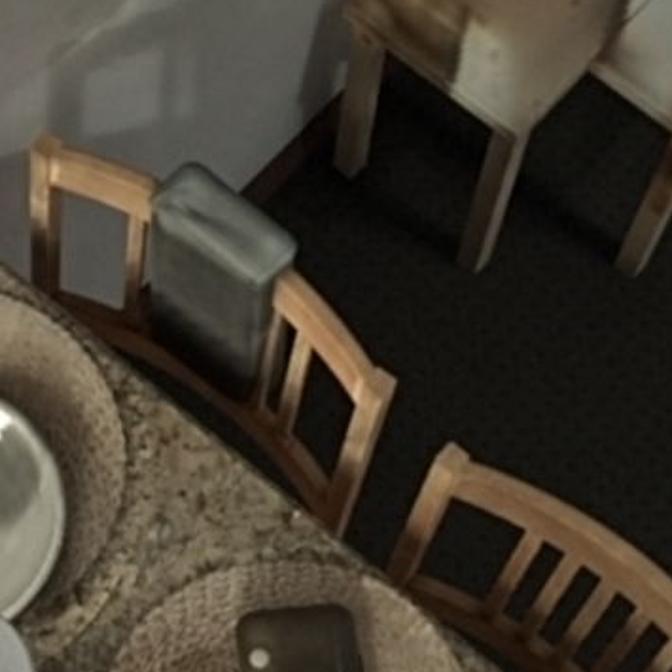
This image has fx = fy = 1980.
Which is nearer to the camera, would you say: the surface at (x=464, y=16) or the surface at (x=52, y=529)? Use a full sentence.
Of the surface at (x=52, y=529) and the surface at (x=464, y=16), the one nearer the lens is the surface at (x=52, y=529).
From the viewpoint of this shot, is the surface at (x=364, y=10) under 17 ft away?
Yes
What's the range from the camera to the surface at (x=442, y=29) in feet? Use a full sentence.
The surface at (x=442, y=29) sits 9.3 ft from the camera.
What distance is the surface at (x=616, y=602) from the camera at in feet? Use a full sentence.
From the viewpoint of this photo, the surface at (x=616, y=602) is 9.9 ft away.
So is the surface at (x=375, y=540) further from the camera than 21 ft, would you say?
No
